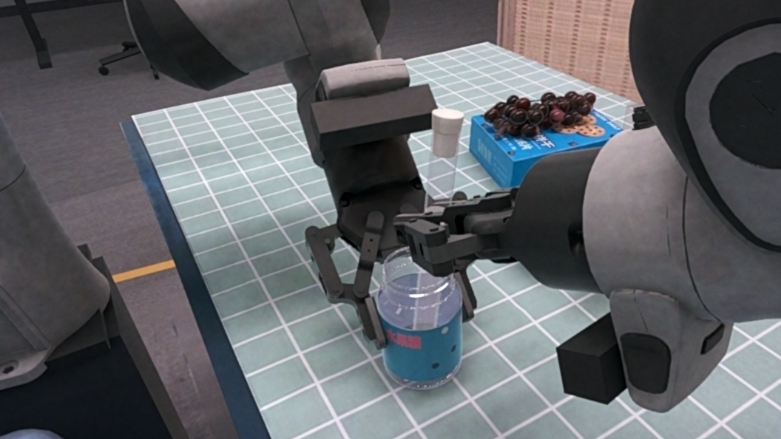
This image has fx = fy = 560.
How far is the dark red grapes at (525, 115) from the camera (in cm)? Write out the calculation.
True size ≈ 13.8 cm
Edge pixels: (484, 119), (591, 110)
Size in the image = sqrt((591 - 484)^2 + (119 - 110)^2) = 107 px
Distance = focal length * true size / size in the image = 560 * 13.8 / 107 = 72.2 cm
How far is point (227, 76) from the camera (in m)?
0.41
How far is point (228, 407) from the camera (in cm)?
43.6
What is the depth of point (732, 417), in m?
0.42
